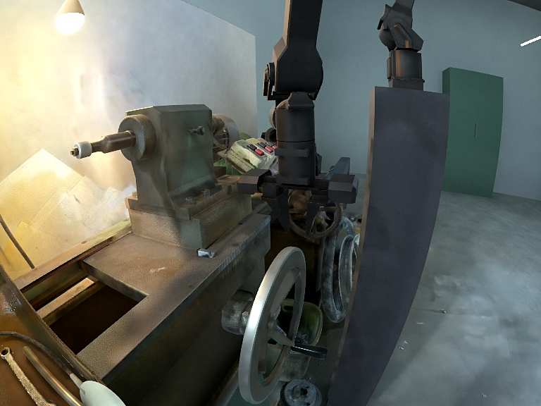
Query: The large silver handwheel at <259, 332> is how far from the straight metal rod at <51, 378>? Measure in cm. Number only.
Result: 24.0
Query: Relative to the camera, is the straight metal rod at <51, 378> nearer than pixel <76, 282>? True or false?
Result: true
Query: What's the distance to the large silver handwheel at <259, 332> from the camera position? Measure in cm. Number only.
Result: 29.4
